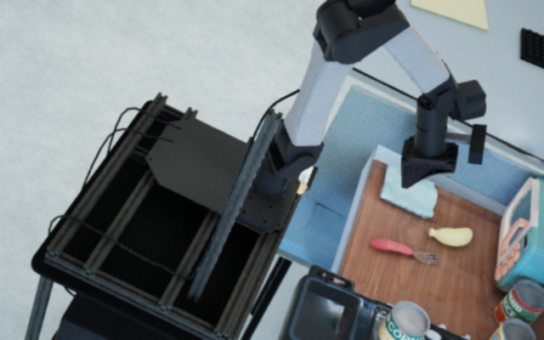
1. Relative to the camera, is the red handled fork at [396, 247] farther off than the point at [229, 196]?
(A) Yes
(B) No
A
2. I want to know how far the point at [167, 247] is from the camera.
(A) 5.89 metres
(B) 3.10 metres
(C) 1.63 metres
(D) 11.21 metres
C
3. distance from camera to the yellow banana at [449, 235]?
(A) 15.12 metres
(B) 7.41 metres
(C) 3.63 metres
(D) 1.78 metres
D
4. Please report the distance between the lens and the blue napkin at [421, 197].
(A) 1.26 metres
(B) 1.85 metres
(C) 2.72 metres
B
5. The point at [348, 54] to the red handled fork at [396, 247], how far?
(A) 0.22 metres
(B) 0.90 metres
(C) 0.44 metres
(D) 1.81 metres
C
